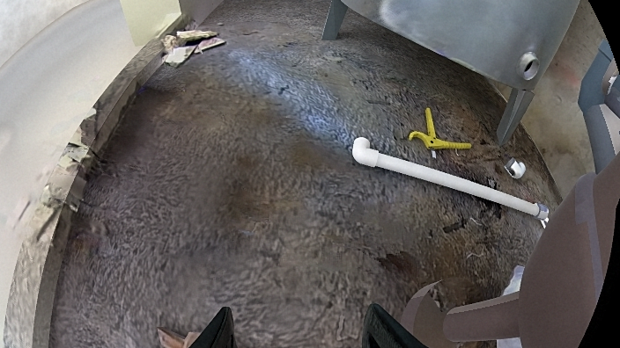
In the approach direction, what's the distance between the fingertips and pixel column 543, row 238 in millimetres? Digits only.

23

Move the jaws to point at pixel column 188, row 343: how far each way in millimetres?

152 to the left and 261 down

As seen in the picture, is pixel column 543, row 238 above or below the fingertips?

above

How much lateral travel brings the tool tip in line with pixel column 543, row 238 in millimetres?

214 to the right

